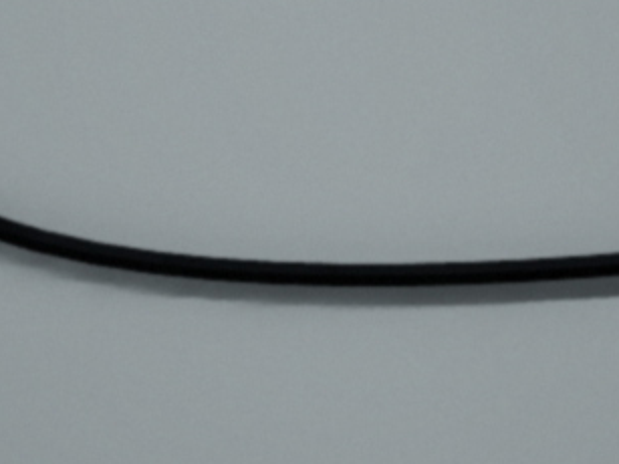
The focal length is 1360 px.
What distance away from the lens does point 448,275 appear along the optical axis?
0.171 m

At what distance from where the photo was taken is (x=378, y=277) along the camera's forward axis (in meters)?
0.172

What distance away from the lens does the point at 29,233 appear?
177 mm

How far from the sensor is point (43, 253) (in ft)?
0.581

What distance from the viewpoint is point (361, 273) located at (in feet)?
0.565

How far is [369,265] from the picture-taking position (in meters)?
0.173
